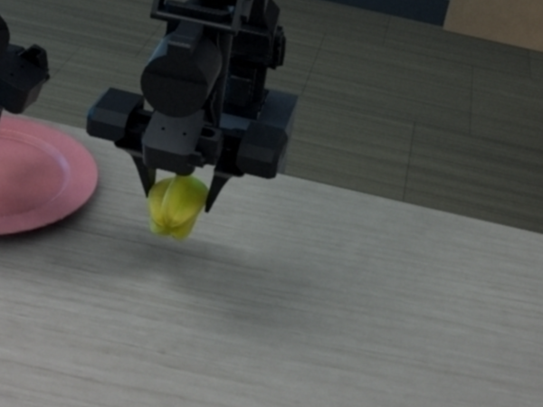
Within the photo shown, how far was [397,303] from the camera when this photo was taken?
1073 mm

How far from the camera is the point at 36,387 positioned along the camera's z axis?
2.943 feet

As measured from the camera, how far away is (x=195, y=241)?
1.114 meters

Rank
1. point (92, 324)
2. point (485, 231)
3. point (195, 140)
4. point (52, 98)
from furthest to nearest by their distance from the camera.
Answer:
point (52, 98)
point (485, 231)
point (92, 324)
point (195, 140)

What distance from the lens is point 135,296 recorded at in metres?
1.020

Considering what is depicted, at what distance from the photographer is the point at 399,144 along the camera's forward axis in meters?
2.796

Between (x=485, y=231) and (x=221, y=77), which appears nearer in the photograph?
(x=221, y=77)

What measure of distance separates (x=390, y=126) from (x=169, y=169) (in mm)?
2012

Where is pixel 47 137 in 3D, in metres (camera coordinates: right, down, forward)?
(-0.265, -0.079, 1.222)

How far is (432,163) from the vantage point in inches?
107.62

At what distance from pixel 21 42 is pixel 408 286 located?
6.990 feet

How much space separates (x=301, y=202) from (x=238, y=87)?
216 mm

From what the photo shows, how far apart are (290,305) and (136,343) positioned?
6.67 inches

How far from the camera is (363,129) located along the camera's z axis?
2835 mm

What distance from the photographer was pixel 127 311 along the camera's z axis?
99.9 cm

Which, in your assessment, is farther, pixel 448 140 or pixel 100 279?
pixel 448 140

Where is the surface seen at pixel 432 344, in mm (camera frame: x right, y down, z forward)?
(162, 142, 1025)

